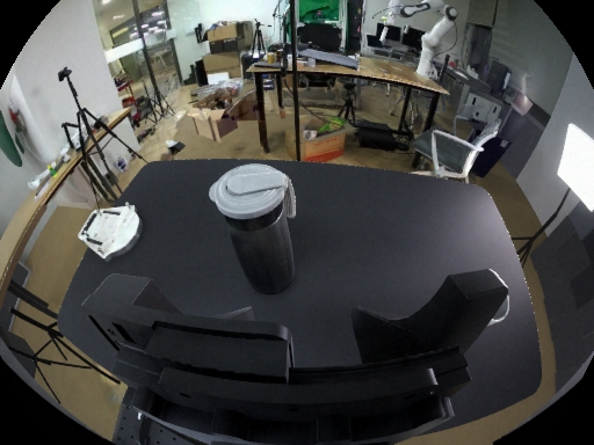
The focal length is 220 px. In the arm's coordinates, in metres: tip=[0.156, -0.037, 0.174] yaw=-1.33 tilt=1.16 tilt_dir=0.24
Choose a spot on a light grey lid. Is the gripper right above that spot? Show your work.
Light grey lid: at (253, 188)
Going straight down, the gripper lands at: (301, 348)
Error right in the image ≈ -0.054 m
Error up in the image ≈ 0.139 m
Image right, in the arm's axes = (cos(yaw), sin(yaw)) = (cos(-1.33), sin(-1.33)) = (0.238, -0.971)
Image up, in the arm's axes = (-sin(yaw), cos(yaw)) = (0.971, 0.238)
Move = error right × image right + error up × image up = -0.054 × (0.238, -0.971) + 0.139 × (0.971, 0.238) = (0.122, 0.086) m
Target = tip + move = (0.156, -0.037) + (0.122, 0.086) = (0.278, 0.049) m
Distance to move = √(0.122² + 0.086²) = 0.149 m
Lined up (within 0.02 m)? 0.149 ≥ 0.02, so no
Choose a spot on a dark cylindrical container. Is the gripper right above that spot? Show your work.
Dark cylindrical container: at (270, 240)
Going straight down, the gripper lands at: (301, 348)
Error right in the image ≈ -0.040 m
Error up in the image ≈ 0.115 m
Image right, in the arm's axes = (cos(yaw), sin(yaw)) = (cos(-1.33), sin(-1.33)) = (0.238, -0.971)
Image up, in the arm's axes = (-sin(yaw), cos(yaw)) = (0.971, 0.238)
Move = error right × image right + error up × image up = -0.040 × (0.238, -0.971) + 0.115 × (0.971, 0.238) = (0.102, 0.066) m
Target = tip + move = (0.156, -0.037) + (0.102, 0.066) = (0.258, 0.029) m
Distance to move = √(0.102² + 0.066²) = 0.121 m
Lined up (within 0.02 m)? 0.121 ≥ 0.02, so no
